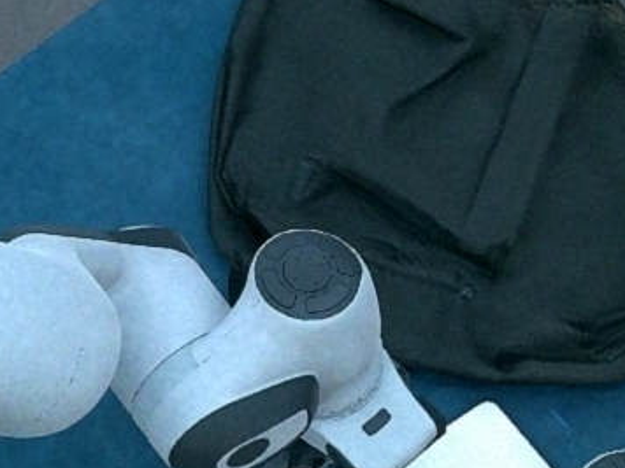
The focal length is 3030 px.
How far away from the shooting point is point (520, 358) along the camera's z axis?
2258 mm

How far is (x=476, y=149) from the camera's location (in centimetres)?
235.1

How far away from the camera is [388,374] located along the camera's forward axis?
2069 millimetres

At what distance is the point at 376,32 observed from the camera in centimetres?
240.2

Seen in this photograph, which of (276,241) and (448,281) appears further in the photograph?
(448,281)

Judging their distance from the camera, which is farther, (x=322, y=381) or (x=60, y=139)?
(x=60, y=139)

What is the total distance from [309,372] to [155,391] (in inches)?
3.99

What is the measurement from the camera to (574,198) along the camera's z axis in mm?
2315

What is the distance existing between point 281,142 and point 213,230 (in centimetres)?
8.7

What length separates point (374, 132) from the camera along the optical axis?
236.0 cm

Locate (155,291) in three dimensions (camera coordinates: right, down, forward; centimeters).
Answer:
(-10.3, 3.8, 198.5)

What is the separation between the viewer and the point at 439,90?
2377 millimetres

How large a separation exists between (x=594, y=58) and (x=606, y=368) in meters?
0.28

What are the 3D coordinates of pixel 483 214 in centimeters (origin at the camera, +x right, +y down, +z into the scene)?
(13.1, -1.5, 232.4)

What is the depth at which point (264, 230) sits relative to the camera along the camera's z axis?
231.2 cm

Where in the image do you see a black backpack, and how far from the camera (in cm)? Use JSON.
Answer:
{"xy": [476, 146], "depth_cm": 235.3}

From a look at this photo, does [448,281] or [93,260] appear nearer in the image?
[93,260]

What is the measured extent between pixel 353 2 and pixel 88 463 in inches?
17.07
